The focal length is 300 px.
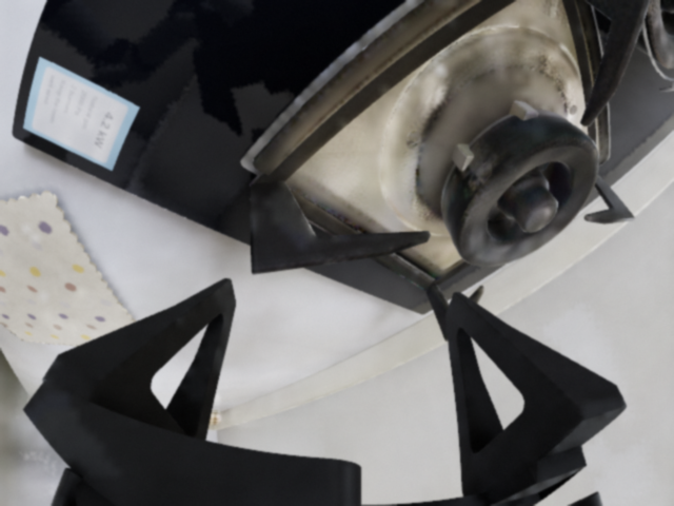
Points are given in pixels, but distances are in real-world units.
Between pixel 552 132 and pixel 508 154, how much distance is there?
31 millimetres

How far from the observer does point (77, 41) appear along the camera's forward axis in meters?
0.072

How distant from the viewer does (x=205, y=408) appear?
91mm

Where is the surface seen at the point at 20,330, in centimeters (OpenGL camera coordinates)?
(-42.5, -10.4, -23.3)

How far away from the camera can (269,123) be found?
0.136m

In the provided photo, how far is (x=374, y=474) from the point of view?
1.203 ft

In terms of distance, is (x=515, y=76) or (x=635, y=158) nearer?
(x=515, y=76)

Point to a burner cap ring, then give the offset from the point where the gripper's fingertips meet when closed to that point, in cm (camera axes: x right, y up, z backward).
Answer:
[539, 212], offset (12.7, 4.4, -4.2)

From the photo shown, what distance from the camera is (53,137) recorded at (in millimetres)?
100

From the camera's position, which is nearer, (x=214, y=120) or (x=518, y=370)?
(x=518, y=370)

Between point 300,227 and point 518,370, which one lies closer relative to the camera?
point 518,370

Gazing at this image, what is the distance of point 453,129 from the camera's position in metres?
0.149

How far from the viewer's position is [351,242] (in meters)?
0.134

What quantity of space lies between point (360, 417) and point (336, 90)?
0.451 meters

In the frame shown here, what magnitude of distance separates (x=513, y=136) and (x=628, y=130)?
192 mm

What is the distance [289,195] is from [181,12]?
0.342 ft

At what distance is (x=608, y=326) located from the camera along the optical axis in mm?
235

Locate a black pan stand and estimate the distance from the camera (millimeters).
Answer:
[285, 211], 145 millimeters

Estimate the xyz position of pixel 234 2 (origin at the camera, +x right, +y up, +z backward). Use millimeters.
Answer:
(-41, 100, -86)
